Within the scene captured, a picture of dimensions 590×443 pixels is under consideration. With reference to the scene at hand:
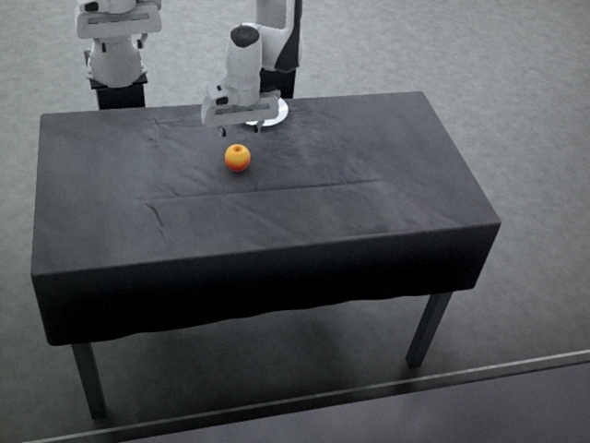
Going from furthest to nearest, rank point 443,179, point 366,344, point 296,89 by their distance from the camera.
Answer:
point 296,89 → point 366,344 → point 443,179

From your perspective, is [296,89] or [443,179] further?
[296,89]

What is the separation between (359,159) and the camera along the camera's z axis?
1864 mm

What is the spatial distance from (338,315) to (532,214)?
1094 mm

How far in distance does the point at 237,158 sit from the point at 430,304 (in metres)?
0.80

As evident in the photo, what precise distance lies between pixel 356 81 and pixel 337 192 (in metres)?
1.89

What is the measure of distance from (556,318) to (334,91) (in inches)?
63.83

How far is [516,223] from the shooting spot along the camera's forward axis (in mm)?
2854

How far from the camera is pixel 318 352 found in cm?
230.3

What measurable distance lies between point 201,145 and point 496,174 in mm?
1739

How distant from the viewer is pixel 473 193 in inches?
71.12

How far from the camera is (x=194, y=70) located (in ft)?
11.29

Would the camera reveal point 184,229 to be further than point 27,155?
No

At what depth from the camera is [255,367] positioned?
2236 mm

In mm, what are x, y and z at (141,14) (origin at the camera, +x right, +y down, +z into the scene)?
(-365, -492, 1536)

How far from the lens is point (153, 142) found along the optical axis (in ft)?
6.01

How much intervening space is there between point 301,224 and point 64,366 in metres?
1.06

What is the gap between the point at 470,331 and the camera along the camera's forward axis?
2.43 metres

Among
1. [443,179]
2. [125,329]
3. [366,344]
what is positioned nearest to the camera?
[125,329]

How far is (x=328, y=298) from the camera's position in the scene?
1.79 m

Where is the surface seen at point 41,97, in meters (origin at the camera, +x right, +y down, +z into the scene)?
(-1.244, -0.607, 3.163)

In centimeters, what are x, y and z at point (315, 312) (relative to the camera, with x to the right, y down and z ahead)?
(7.8, 34.1, 242.2)

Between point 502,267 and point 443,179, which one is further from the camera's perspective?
point 502,267
